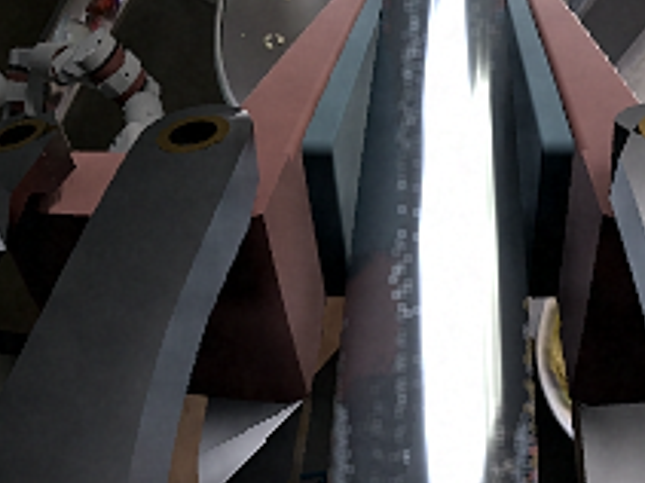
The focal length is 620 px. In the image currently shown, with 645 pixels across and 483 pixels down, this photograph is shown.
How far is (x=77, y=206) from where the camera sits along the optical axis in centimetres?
5.0

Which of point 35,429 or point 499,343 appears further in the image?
point 499,343

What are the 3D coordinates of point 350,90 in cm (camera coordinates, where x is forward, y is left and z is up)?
(6.5, -0.3, 1.6)

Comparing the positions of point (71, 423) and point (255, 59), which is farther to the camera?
point (255, 59)

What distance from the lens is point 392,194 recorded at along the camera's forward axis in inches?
2.44

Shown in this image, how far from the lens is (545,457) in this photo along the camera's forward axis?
78.3 cm

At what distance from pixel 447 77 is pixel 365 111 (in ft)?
0.037

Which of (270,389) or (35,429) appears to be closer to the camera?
(35,429)

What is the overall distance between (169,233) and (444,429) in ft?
0.086

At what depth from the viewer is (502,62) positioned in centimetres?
7.4

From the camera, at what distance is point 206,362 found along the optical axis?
5.8 cm

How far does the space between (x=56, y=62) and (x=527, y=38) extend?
0.746 m

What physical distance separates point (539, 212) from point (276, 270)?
2.5cm

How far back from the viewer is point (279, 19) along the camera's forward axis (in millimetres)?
542

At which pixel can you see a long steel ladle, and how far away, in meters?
(441, 126), 0.064 meters

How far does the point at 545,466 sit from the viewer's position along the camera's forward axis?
0.780 metres

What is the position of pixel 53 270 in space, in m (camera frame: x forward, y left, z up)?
(0.054, 0.025, -0.003)

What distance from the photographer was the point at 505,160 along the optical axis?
0.065m
